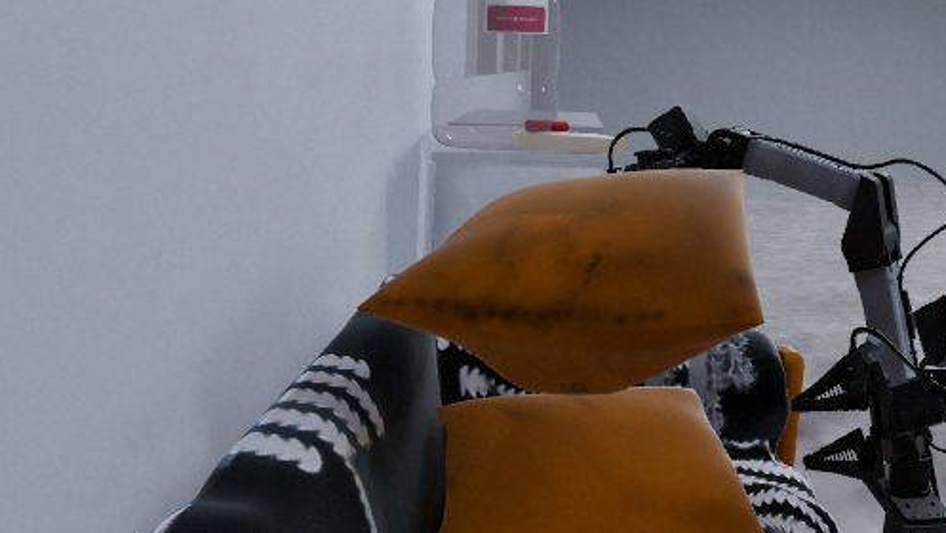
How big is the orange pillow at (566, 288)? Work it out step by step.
Real size ≈ 37.1 cm
Edges: (379, 317), (751, 261)
Size in pixels = √((751 - 379)² + (317 - 261)²) = 376 px
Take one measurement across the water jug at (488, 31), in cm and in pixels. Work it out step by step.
Real size ≈ 26.3 cm
Edges: (432, 31), (559, 33)
Size in pixels = √((559 - 432)² + (33 - 31)²) = 127 px
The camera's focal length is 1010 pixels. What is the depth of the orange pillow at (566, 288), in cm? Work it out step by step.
Depth = focal length × real size / size in pixels = 1010 × 37.1 / 376 = 99.7 cm
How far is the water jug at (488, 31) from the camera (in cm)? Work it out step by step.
Depth = focal length × real size / size in pixels = 1010 × 26.3 / 127 = 209.2 cm
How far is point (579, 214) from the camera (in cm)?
107.9
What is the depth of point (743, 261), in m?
0.990
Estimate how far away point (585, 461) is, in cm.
112.0
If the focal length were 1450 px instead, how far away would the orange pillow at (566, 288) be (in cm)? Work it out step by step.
Depth = focal length × real size / size in pixels = 1450 × 37.1 / 376 = 143.1 cm
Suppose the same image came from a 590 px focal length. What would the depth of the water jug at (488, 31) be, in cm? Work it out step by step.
Depth = focal length × real size / size in pixels = 590 × 26.3 / 127 = 122.2 cm
